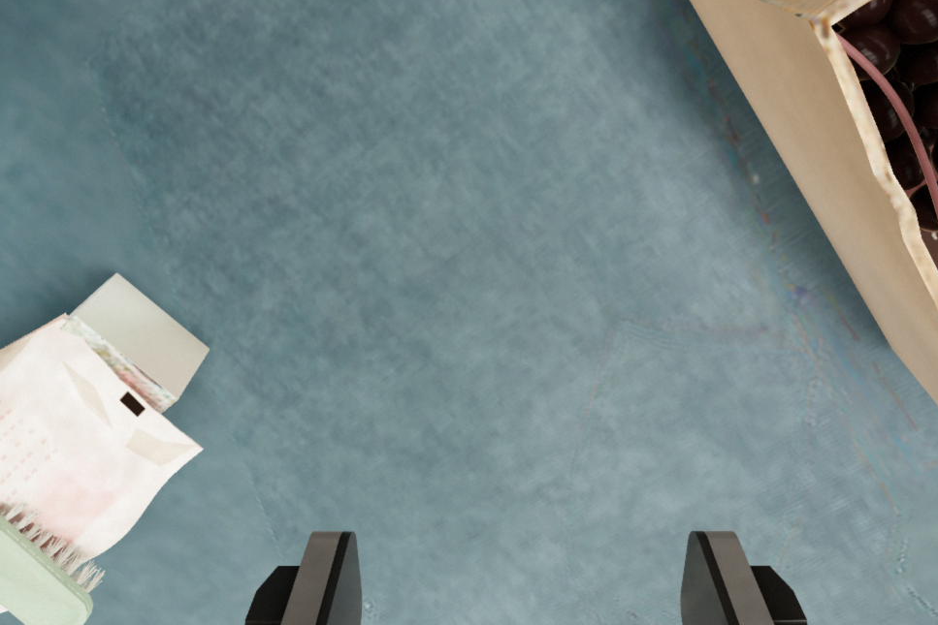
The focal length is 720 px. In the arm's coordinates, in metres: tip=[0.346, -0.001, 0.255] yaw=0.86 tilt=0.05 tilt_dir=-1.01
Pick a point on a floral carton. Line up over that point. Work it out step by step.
Floral carton: at (159, 373)
Going straight down, the gripper lands at: (513, 164)
Error right in the image ≈ -0.161 m
Error up in the image ≈ -0.090 m
Image right, in the arm's axes = (cos(yaw), sin(yaw)) = (cos(0.86), sin(0.86)) = (0.652, 0.758)
Image up, in the arm's axes = (-sin(yaw), cos(yaw)) = (-0.758, 0.652)
Move = error right × image right + error up × image up = -0.161 × (0.652, 0.758) + (-0.090) × (-0.758, 0.652) = (-0.037, -0.181) m
Target = tip + move = (0.346, -0.001) + (-0.037, -0.181) = (0.309, -0.182) m
Length of the move = √((-0.037)² + (-0.181)²) = 0.185 m
Lined up already (within 0.02 m)? 0.185 ≥ 0.02, so no
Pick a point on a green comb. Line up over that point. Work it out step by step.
Green comb: at (46, 598)
Going straight down, the gripper lands at: (513, 164)
Error right in the image ≈ -0.208 m
Error up in the image ≈ -0.177 m
Image right, in the arm's axes = (cos(yaw), sin(yaw)) = (cos(0.86), sin(0.86)) = (0.652, 0.758)
Image up, in the arm's axes = (-sin(yaw), cos(yaw)) = (-0.758, 0.652)
Move = error right × image right + error up × image up = -0.208 × (0.652, 0.758) + (-0.177) × (-0.758, 0.652) = (-0.001, -0.273) m
Target = tip + move = (0.346, -0.001) + (-0.001, -0.273) = (0.345, -0.274) m
Length of the move = √((-0.001)² + (-0.273)²) = 0.273 m
Lined up already (within 0.02 m)? 0.273 ≥ 0.02, so no
